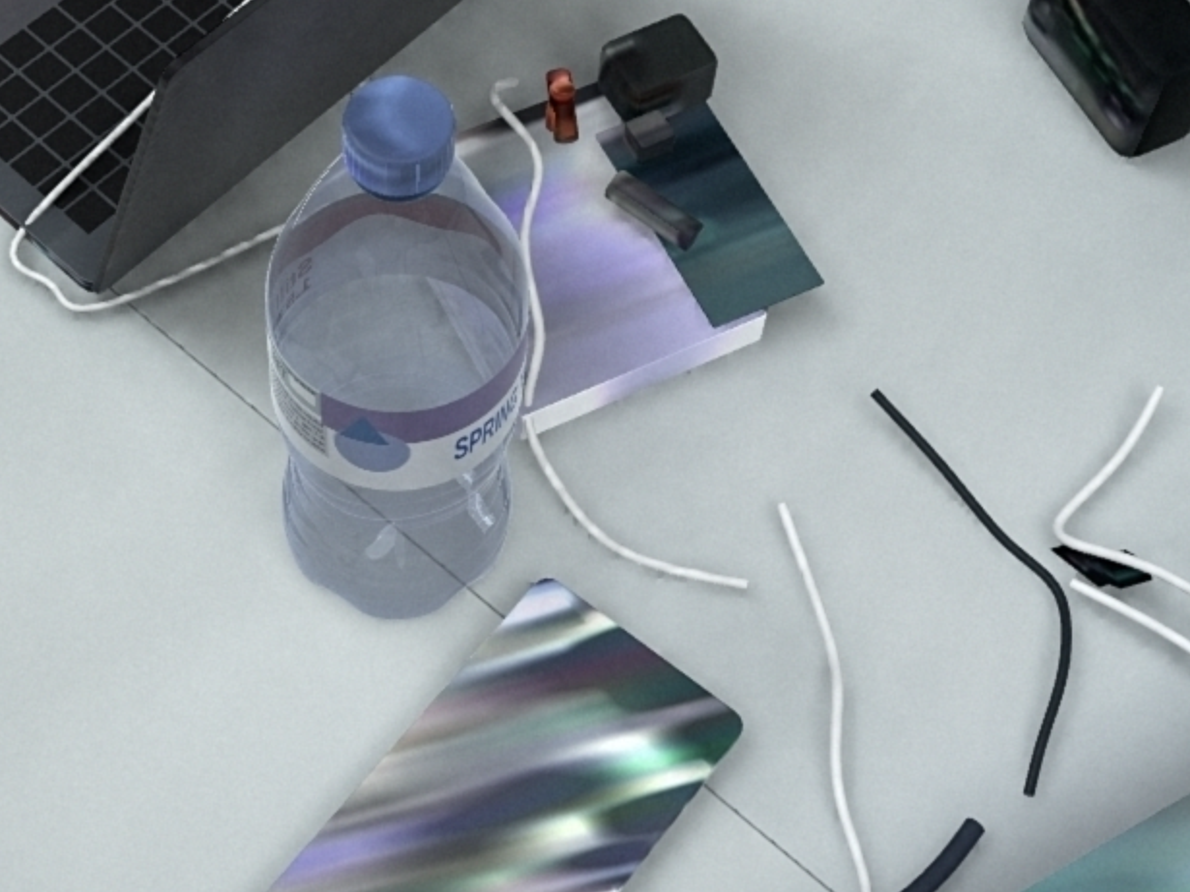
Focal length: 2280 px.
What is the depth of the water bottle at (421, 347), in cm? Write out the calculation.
Actual size ≈ 9.6 cm
Opposite edges: (267, 347), (526, 347)
Size in the image = 526 - 267 = 259 px
Depth = focal length × actual size / size in the image = 2280 × 9.6 / 259 = 84.5 cm
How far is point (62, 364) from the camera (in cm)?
104.7
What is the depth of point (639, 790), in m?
0.939
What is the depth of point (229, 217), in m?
1.101
